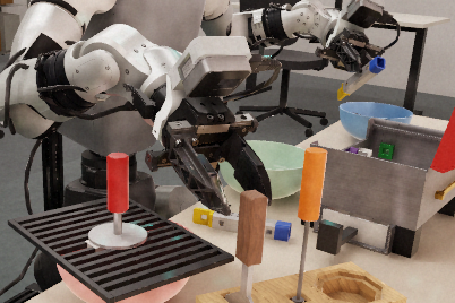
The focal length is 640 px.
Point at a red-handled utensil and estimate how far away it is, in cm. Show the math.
Position in the image: (103, 236)
Edges: (117, 152), (117, 249)
Size in pixels = 249 - 152 = 97 px
Actual size ~ 8.2 cm
Depth = focal length * actual size / size in pixels = 640 * 8.2 / 97 = 54.1 cm
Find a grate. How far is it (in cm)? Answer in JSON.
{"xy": [157, 268], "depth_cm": 51.5}
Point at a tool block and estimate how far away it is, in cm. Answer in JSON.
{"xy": [341, 296], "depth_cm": 56.6}
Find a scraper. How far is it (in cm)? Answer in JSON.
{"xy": [246, 251], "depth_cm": 46.8}
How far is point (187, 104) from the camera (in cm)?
50.4
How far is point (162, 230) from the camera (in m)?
0.587
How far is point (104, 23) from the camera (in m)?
0.816
